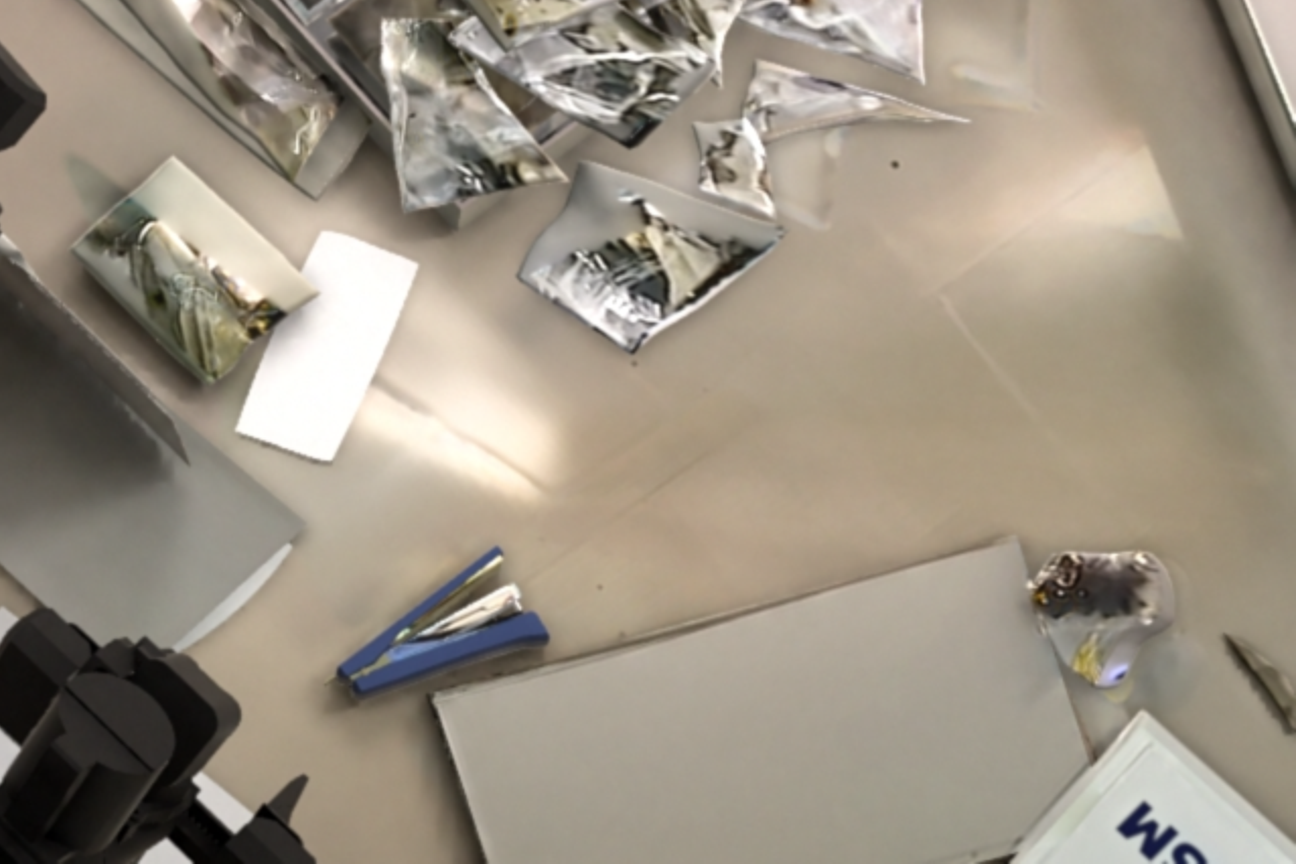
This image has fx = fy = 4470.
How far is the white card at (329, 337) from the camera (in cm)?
272.3
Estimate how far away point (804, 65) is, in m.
2.666
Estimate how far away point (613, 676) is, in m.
2.506
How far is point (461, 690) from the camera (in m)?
2.500
